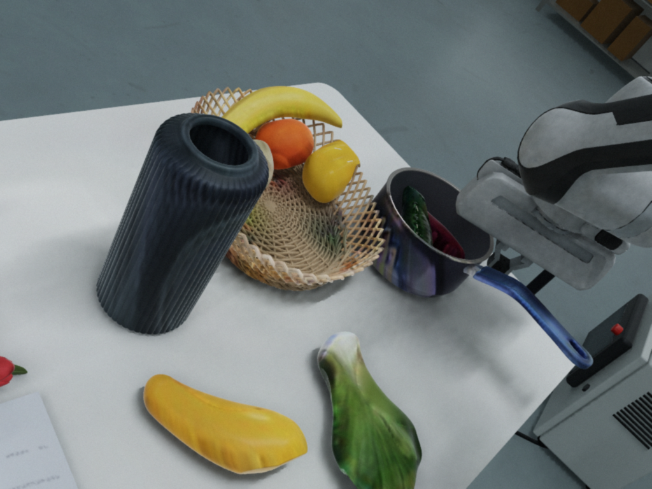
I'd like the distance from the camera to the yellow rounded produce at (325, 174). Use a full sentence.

The camera sees the yellow rounded produce at (325, 174) at a depth of 81.6 cm.

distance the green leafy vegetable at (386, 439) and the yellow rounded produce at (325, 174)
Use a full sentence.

Going straight from the green leafy vegetable at (386, 439) to the yellow rounded produce at (325, 174) covers 34.0 cm.

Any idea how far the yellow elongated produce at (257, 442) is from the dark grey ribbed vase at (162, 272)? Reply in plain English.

Straight-line distance, the yellow elongated produce at (257, 442) to the dark grey ribbed vase at (162, 272): 16.2 cm.

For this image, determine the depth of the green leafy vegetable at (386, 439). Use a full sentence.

The scene depth at the green leafy vegetable at (386, 439) is 61.7 cm.

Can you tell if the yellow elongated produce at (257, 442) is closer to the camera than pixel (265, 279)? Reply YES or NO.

YES

